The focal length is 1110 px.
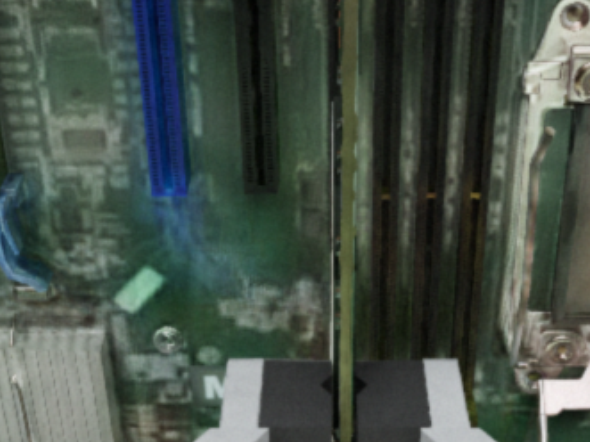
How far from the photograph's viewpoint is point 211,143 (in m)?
0.249

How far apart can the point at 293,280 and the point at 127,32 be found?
71 mm

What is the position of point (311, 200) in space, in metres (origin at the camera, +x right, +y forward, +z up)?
(0.004, 0.256, 0.005)

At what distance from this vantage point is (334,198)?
0.139m

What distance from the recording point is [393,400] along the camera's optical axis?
5.69 inches

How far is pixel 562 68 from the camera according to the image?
0.236 meters

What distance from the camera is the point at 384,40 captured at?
0.231m

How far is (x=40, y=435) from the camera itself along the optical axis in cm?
28.1

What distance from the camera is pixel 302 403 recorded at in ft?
0.473

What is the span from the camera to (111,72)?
0.793 feet

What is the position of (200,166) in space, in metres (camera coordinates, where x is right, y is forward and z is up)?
(-0.021, 0.252, 0.012)
